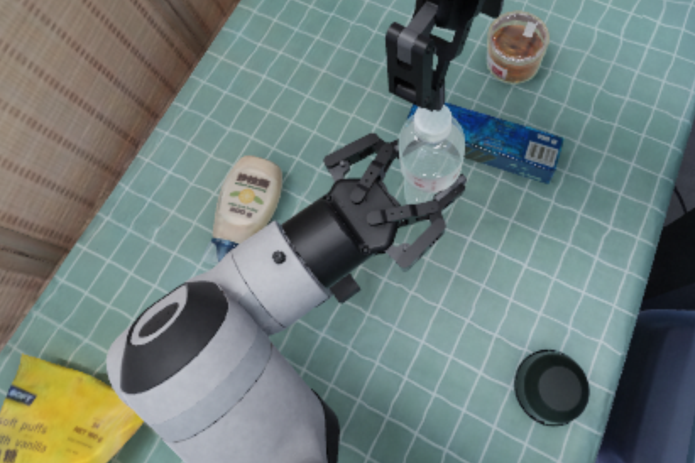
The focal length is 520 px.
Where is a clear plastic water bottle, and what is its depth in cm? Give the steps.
Pixel: (423, 178)
Edges: (399, 159), (463, 159)
Apparent size = 463 - 399 = 64 px
Actual size: about 5.6 cm
Depth = focal length * actual size / apparent size = 520 * 5.6 / 64 = 45.5 cm
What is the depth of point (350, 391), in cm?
62.9
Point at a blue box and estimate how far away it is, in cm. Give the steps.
Pixel: (516, 144)
Edges: (491, 165), (505, 120)
Apparent size = sqrt((505 - 491)^2 + (165 - 120)^2) = 47 px
Actual size: about 6.4 cm
Depth = focal length * actual size / apparent size = 520 * 6.4 / 47 = 70.8 cm
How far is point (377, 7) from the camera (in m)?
0.828
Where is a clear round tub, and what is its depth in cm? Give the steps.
Pixel: (525, 73)
Edges: (487, 64), (535, 73)
Apparent size = sqrt((535 - 487)^2 + (73 - 64)^2) = 49 px
Actual size: about 7.1 cm
Depth = focal length * actual size / apparent size = 520 * 7.1 / 49 = 75.3 cm
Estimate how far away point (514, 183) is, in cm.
71.3
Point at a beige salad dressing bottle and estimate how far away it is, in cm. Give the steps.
Pixel: (254, 203)
Edges: (234, 241), (262, 159)
Apparent size = sqrt((262 - 234)^2 + (241 - 159)^2) = 87 px
Actual size: about 11.3 cm
Depth = focal length * actual size / apparent size = 520 * 11.3 / 87 = 67.5 cm
